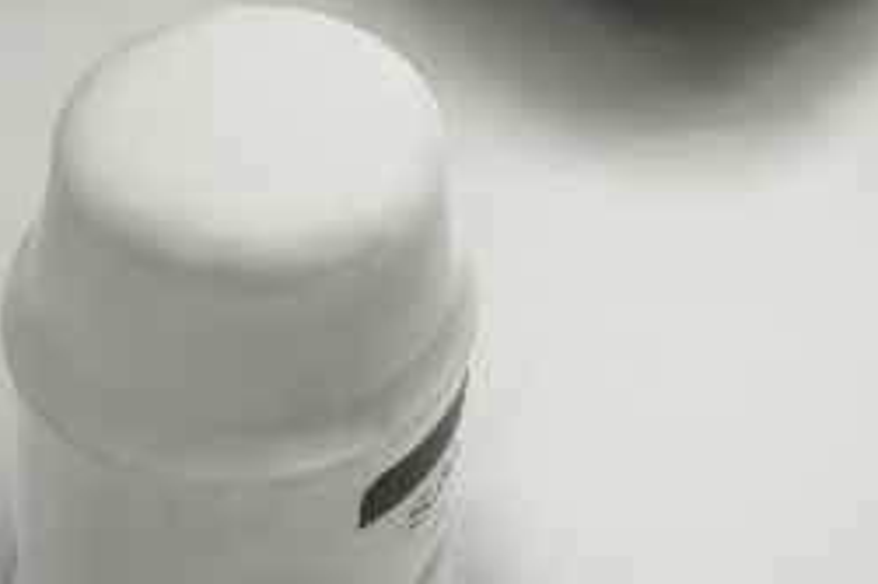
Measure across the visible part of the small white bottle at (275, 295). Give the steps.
Real span ≈ 3.8 cm
Edge pixels: (3, 295), (478, 295)
Apparent span = 478 − 3 = 475 px
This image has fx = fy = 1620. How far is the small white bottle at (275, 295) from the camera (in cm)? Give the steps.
Depth = focal length × real span / apparent span = 1620 × 3.8 / 475 = 13.0 cm
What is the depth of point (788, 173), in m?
0.231
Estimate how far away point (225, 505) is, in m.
0.124
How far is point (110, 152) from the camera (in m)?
0.117
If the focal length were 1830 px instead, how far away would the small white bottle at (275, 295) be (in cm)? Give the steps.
Depth = focal length × real span / apparent span = 1830 × 3.8 / 475 = 14.6 cm
